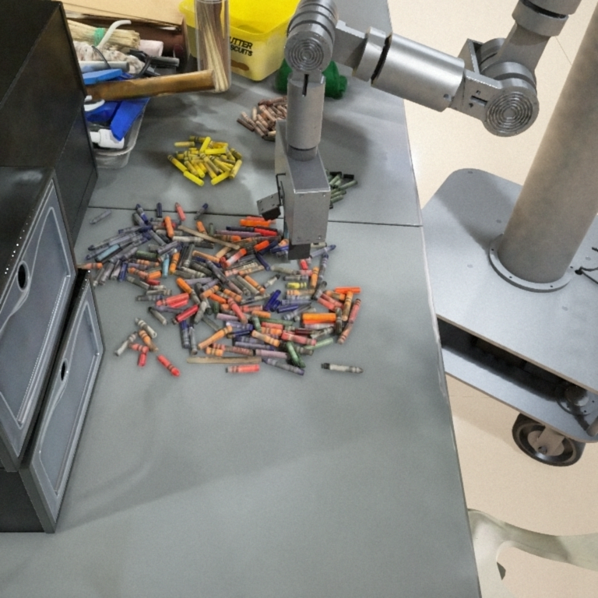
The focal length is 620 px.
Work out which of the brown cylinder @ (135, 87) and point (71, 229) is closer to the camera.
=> Point (71, 229).
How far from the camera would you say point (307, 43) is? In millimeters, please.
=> 658 mm.
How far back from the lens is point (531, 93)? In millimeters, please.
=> 711 mm.
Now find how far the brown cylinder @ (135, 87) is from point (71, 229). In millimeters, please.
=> 293 mm.
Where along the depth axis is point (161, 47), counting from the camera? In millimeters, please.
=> 1218 mm.
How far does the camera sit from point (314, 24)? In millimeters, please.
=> 662 mm.
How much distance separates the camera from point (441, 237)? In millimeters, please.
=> 1469 mm.
